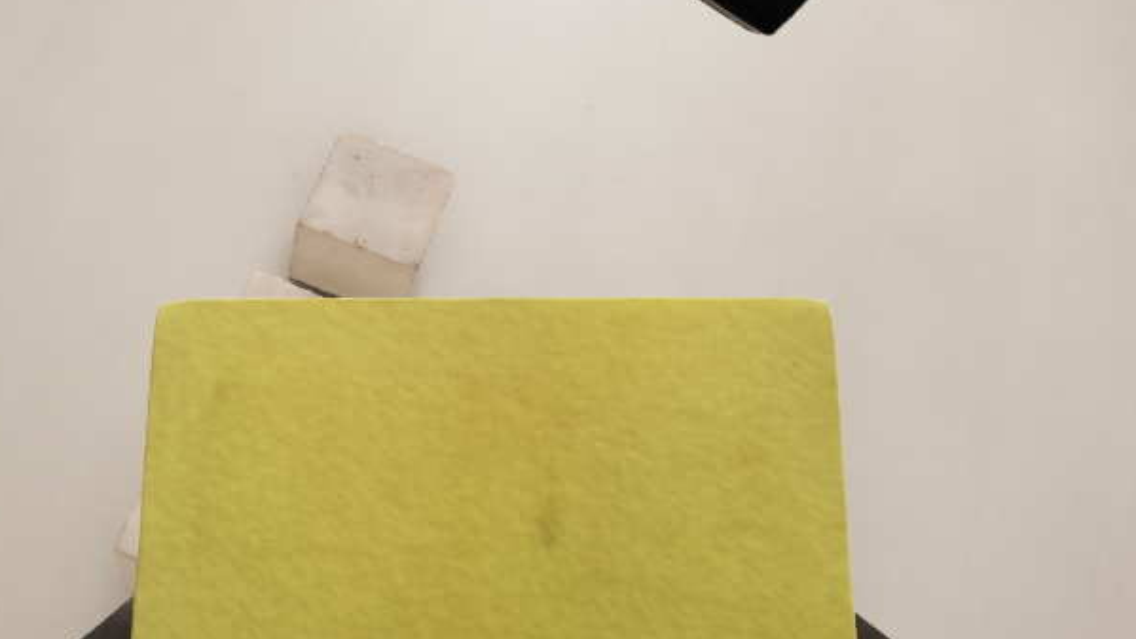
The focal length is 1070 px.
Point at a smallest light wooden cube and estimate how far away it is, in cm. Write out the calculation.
Location: (348, 230)
Edges: (308, 197), (426, 247)
Size in the image = √((426 - 308)² + (247 - 197)²) = 128 px
Real size ≈ 4.0 cm
Depth = focal length · real size / size in the image = 1070 · 4.0 / 128 = 33.4 cm
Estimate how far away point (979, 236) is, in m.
0.44
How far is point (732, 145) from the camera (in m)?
0.43
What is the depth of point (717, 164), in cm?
42.1
